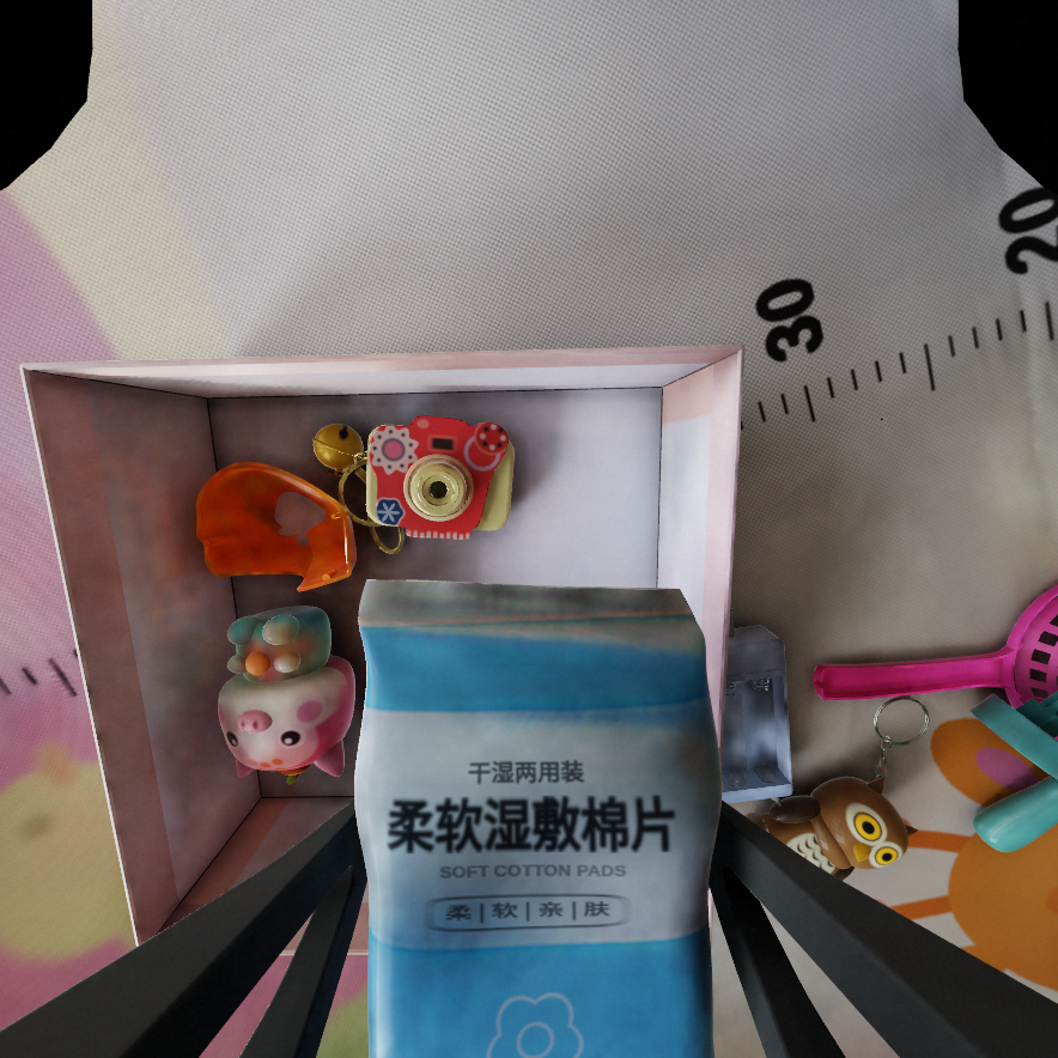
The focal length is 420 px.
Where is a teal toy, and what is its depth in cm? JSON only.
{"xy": [1046, 802], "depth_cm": 18.9}
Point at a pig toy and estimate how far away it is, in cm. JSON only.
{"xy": [273, 711], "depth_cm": 15.5}
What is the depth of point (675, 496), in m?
0.16
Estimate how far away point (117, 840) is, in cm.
13.6
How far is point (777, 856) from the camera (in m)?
0.08
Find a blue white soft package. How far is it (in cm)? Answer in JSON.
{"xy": [537, 782], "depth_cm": 7.9}
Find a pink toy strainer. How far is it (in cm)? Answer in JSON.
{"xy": [923, 681], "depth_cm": 19.6}
